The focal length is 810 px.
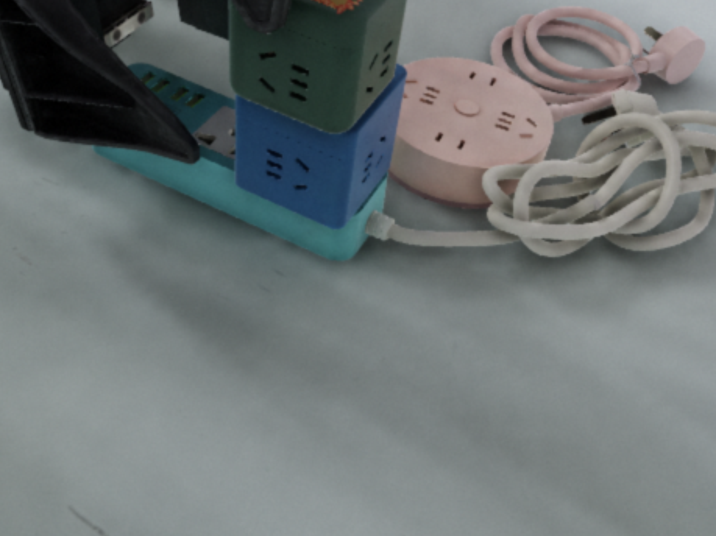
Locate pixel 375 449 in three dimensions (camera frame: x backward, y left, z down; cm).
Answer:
(-34.0, -0.7, 7.7)

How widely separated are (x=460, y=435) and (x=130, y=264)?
177mm

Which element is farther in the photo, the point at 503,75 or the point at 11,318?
the point at 503,75

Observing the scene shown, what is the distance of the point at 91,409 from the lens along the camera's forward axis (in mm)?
338

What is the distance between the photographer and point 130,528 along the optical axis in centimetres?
30.6

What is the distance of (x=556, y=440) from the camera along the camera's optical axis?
1.157ft

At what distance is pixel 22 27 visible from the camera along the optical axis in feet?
1.154

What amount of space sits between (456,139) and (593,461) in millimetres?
185

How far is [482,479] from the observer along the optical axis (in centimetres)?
33.6

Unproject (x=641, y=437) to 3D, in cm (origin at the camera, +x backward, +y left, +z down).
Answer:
(-35.9, -12.8, 7.6)

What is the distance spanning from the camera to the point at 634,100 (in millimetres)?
475

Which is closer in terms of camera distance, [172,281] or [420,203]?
[172,281]

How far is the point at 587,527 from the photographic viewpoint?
1.072ft

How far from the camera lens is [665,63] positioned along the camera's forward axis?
1.742 ft

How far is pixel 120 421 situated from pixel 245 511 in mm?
66

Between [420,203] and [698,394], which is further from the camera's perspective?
[420,203]

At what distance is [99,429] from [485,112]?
0.874 feet
